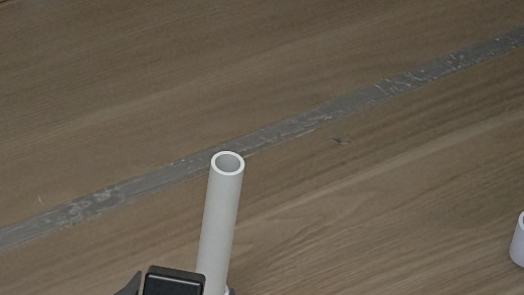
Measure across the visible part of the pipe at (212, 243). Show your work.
Real size ≈ 2.6 cm
Endpoints: (199, 242), (231, 246)
Size in the image = √((231 − 199)² + (246 − 242)²) = 32 px
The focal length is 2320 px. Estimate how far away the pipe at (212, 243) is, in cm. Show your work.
Distance = focal length × real size ÷ size in the image = 2320 × 2.6 ÷ 32 = 188.5 cm
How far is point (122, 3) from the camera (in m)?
2.170
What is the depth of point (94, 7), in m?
2.162
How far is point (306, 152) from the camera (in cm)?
206.6
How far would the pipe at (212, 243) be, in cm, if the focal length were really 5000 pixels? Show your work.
Distance = focal length × real size ÷ size in the image = 5000 × 2.6 ÷ 32 = 406.2 cm
